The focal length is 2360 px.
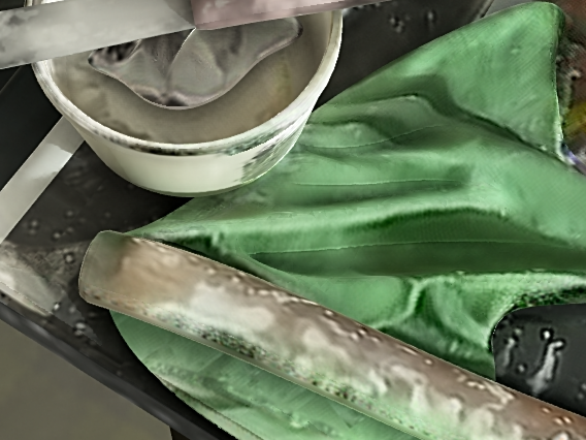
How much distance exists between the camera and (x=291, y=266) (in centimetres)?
88.1

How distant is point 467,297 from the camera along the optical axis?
34.08 inches

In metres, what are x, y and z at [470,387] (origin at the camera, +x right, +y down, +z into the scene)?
(0.063, 0.059, 0.836)

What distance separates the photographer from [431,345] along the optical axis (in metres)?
0.866

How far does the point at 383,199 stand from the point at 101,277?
0.364 ft

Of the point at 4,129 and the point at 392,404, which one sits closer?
the point at 392,404

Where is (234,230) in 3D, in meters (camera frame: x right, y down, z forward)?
(-0.022, 0.004, 0.876)

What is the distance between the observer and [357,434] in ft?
2.798

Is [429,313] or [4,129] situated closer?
[429,313]

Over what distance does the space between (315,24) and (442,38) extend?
5.5 cm

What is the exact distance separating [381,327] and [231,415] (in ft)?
0.211

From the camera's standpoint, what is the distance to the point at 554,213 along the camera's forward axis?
0.882 meters

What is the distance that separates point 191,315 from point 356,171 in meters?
0.089

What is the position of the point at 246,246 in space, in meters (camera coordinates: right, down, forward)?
(-0.017, 0.010, 0.879)

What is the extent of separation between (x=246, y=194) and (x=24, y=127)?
99mm

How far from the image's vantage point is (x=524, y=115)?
90.3 centimetres

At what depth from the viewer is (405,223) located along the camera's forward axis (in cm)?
88.0

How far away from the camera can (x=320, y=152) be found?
35.49 inches

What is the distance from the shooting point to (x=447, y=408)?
0.833m

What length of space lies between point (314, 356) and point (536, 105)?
140mm

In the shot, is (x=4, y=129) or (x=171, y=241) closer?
(x=171, y=241)
